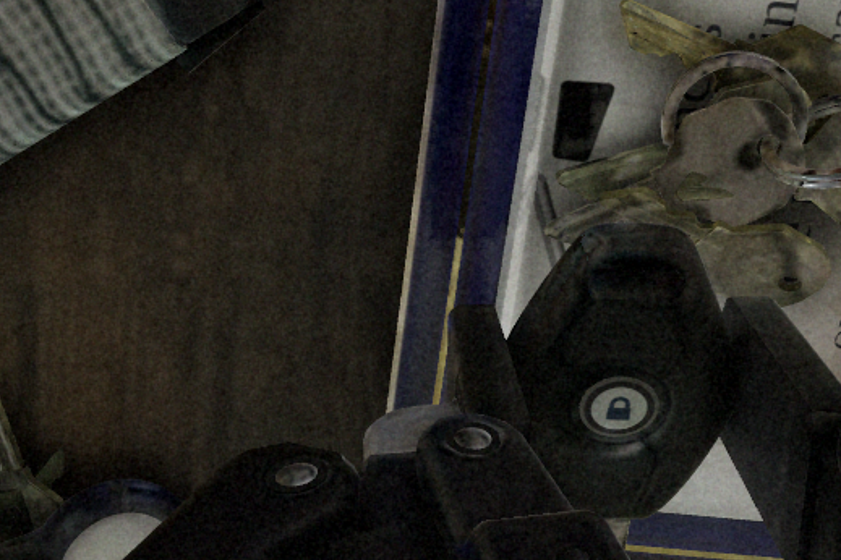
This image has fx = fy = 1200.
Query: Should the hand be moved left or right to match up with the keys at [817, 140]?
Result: It's right for the keys at [817, 140].
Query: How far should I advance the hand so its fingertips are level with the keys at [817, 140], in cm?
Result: 7.1 cm forward.
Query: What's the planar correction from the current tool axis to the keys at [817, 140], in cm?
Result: You'd move 5.2 cm right and 1.3 cm up.
